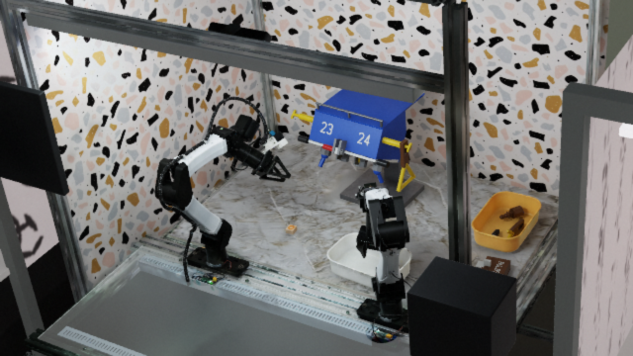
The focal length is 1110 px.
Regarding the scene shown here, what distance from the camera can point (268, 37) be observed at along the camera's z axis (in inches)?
106.24

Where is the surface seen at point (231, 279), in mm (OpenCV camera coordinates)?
(-259, 310, 3390)

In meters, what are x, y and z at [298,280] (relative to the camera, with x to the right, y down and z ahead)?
(-0.055, 0.310, 3.357)

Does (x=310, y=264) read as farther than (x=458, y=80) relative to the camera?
Yes

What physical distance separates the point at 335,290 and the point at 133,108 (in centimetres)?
84.8

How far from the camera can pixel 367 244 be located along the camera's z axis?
3.222 metres

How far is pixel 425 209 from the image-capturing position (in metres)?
3.609

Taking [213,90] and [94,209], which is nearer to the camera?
[94,209]

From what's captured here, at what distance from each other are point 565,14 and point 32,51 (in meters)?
1.545

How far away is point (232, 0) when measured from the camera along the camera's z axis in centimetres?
377.0

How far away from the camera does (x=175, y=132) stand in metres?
3.662

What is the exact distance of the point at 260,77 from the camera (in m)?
4.012

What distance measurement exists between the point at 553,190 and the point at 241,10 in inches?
48.03

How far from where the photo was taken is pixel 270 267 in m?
3.435

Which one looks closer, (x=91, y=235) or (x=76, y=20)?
(x=76, y=20)

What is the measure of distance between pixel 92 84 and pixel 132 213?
1.588ft

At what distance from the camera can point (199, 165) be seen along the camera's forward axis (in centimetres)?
321.0
